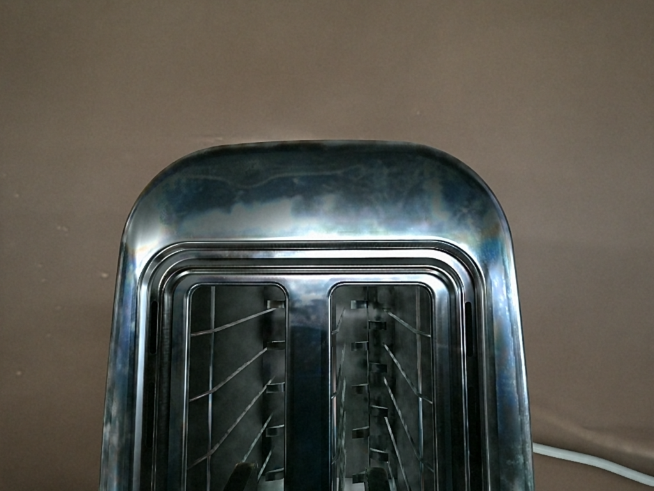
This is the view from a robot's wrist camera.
(1) is the point at (38, 282) closer than 50 cm to the camera
Solution: Yep
(2) Checking: how far is the white cord at (558, 451) from my camera right now?
Solution: ~29.2 cm
(3) Looking at this photo, what's the depth of the point at (633, 366)?
Solution: ~30.1 cm
(4) whats closer to the camera the point at (270, 474) or the point at (369, 78)
Solution: The point at (270, 474)
(5) distance camera the point at (322, 319)
Solution: ~13.7 cm
(6) How far back from the lens is the point at (343, 93)?
Solution: ~33.3 cm
(7) what is distance of the point at (327, 429) to the camera
Solution: ~13.3 cm
